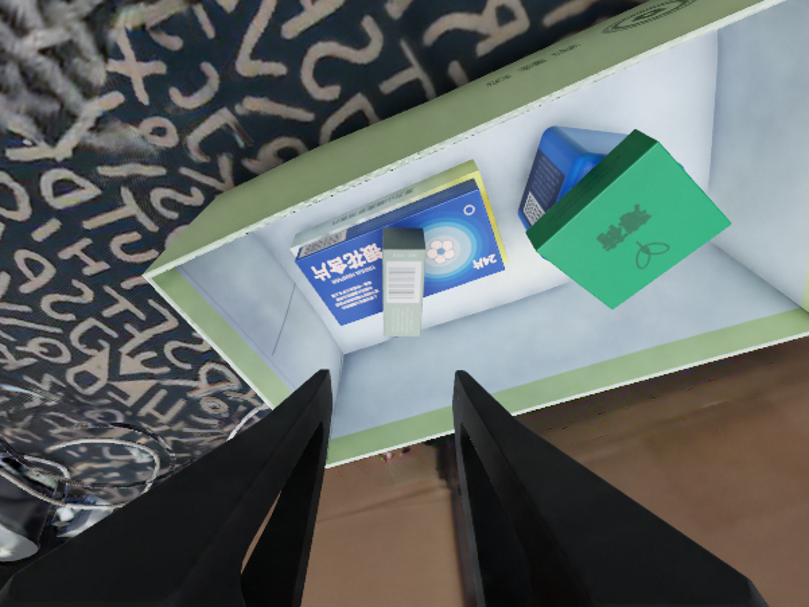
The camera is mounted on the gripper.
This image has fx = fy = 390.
The gripper's vertical error to the green small carton @ x=638, y=221, expressed in its own frame, is 2.9 cm up.
Measured along the approach axis, the fingertips are short of the yellow white medicine carton @ x=430, y=183 by 13.1 cm.
From the hand's current position, the yellow white medicine carton @ x=430, y=183 is to the right.
Laterally, the blue medicine carton @ x=331, y=263 lies away from the gripper tips by 3.6 cm to the left.
To land the fingertips on the grey green pack @ x=409, y=248, translate the gripper 0.7 cm to the right, 0.9 cm up and 8.8 cm forward.
The alignment correction needed for the point at x=119, y=181 in the gripper frame is 16.2 cm to the left and 3.0 cm up.
The green small carton @ x=638, y=221 is positioned to the gripper's right.
With respect to the fingers, the point at x=353, y=308 is located on the left.
